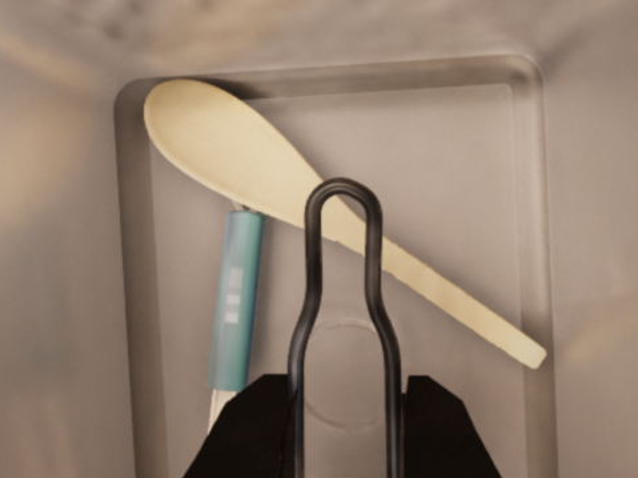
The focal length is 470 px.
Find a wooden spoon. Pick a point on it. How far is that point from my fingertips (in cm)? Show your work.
Where the fingertips would meet: pixel (346, 403), depth ≈ 9.3 cm
Wooden spoon: pixel (236, 156), depth ≈ 15.9 cm
Forward = object depth - fingertip depth = 15.9 - 9.3 = 6.6 cm
Right of the fingertips ≈ -3.9 cm
Down from the fingertips ≈ -5.4 cm
Straight-line distance = sqrt(forward^2 + right^2 + down^2) = sqrt(6.6^2 + (-3.9)^2 + (-5.4)^2) = 9.4 cm
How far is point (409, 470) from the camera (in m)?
0.068
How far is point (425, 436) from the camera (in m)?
0.074
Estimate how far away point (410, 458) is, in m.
0.070
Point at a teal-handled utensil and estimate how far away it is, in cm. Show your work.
Pixel: (237, 305)
Opposite edges: (214, 315), (255, 320)
Apparent size = sqrt((255 - 214)^2 + (320 - 315)^2) = 41 px
Actual size ≈ 1.4 cm
Depth = focal length * actual size / apparent size = 470 * 1.4 / 41 = 16.0 cm
